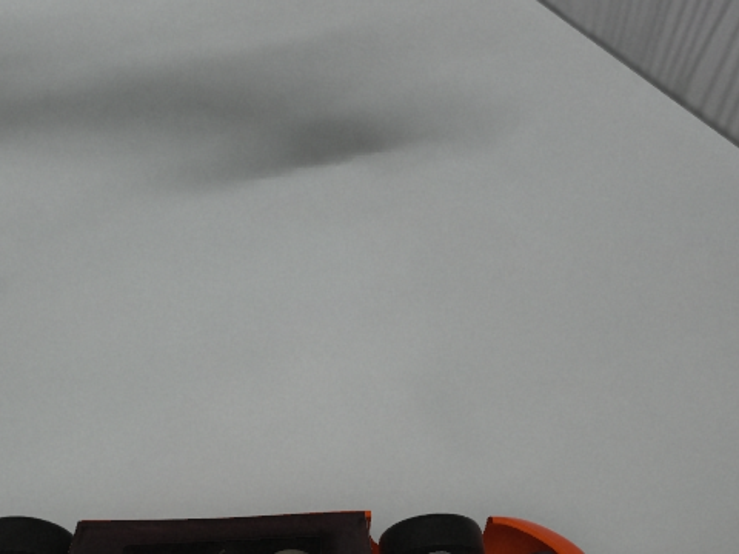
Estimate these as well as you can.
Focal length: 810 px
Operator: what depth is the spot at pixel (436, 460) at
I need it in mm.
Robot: 248
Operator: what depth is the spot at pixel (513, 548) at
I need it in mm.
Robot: 205
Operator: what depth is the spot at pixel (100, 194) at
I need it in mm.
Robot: 334
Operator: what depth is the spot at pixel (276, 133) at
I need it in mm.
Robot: 372
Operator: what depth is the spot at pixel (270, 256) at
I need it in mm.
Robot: 312
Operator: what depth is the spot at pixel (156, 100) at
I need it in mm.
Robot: 387
